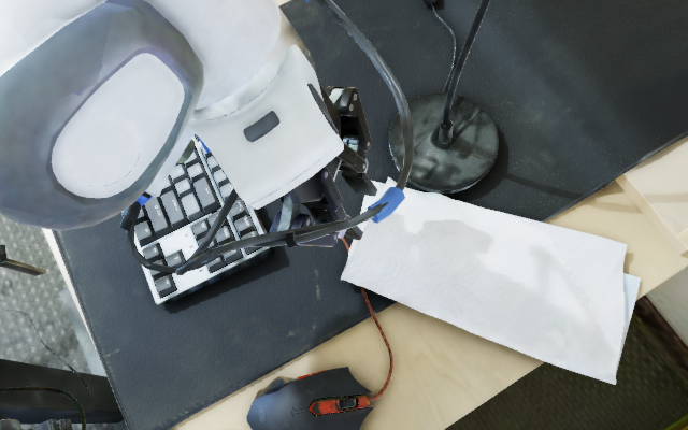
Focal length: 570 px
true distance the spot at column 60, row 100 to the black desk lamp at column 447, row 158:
462 millimeters
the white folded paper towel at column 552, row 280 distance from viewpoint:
586 millimeters
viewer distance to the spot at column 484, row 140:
634 millimeters
